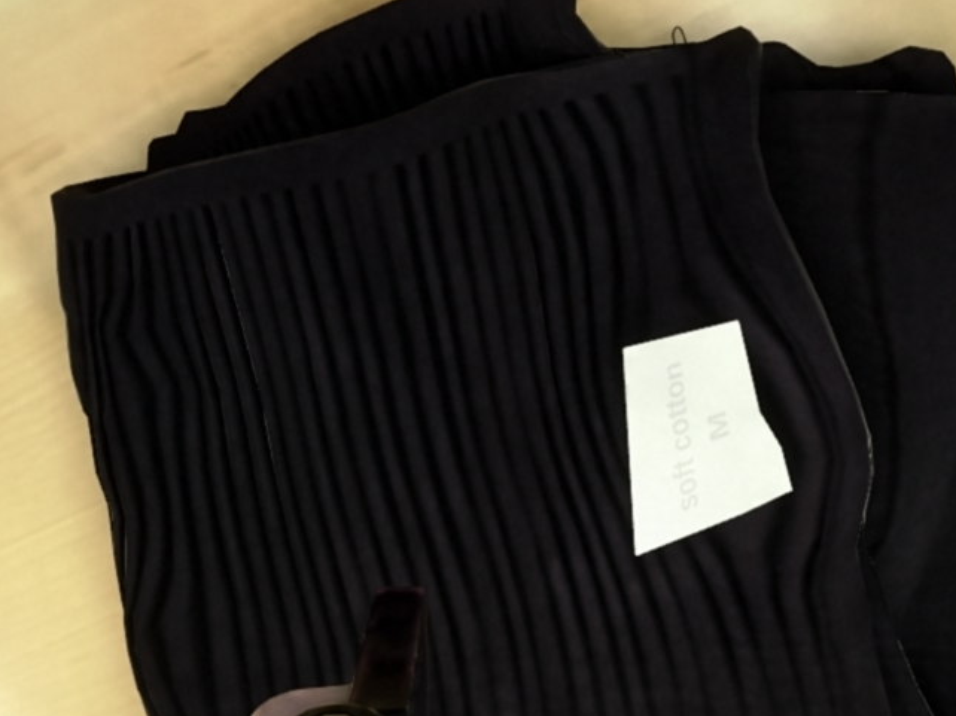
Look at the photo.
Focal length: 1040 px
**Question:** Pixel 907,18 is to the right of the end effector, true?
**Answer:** Yes.

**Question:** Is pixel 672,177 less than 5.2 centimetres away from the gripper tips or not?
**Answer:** No.

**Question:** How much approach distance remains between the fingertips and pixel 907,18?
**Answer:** 86 millimetres.

